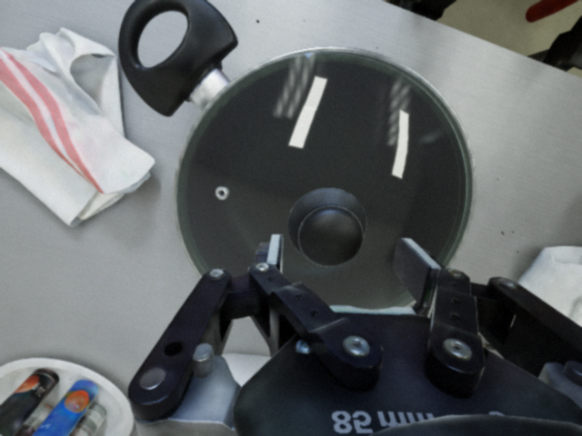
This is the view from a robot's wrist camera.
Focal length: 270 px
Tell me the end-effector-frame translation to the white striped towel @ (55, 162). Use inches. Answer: left 11.6, up 1.2 and forward 6.1
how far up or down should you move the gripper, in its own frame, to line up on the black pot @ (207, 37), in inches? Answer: up 5.0
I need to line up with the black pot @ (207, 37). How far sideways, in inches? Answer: left 3.3
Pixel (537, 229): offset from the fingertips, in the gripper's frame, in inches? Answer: right 11.4, down 2.3 and forward 6.7
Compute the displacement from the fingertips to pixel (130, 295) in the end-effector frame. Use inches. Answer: left 10.0, down 6.2 and forward 6.5
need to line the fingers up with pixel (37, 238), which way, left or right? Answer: left
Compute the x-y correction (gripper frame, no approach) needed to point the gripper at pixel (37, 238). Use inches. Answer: left 14.0 and down 2.7
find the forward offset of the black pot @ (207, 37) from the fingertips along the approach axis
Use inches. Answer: 2.3
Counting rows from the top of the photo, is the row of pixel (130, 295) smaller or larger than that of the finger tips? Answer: larger
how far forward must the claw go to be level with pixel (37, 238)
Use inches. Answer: 6.4
